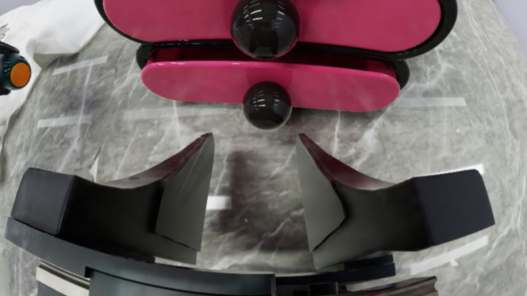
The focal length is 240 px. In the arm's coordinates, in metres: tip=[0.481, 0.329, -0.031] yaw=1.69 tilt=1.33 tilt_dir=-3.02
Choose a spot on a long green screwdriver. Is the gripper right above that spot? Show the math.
Long green screwdriver: at (18, 70)
Going straight down, the gripper lands at: (257, 149)
Offset right in the image ≈ -0.159 m
Offset up in the image ≈ 0.026 m
Image right, in the arm's axes = (cos(yaw), sin(yaw)) = (cos(1.69), sin(1.69)) = (-0.119, 0.993)
Image up, in the arm's axes = (-sin(yaw), cos(yaw)) = (-0.993, -0.119)
Move = offset right * image right + offset up * image up = -0.159 * (-0.119, 0.993) + 0.026 * (-0.993, -0.119) = (-0.007, -0.161) m
New position = tip + move = (0.481, 0.329) + (-0.007, -0.161) = (0.474, 0.168) m
Length of the move = sqrt((-0.007)^2 + (-0.161)^2) = 0.161 m
Lined up (within 0.02 m)? 0.161 >= 0.02, so no
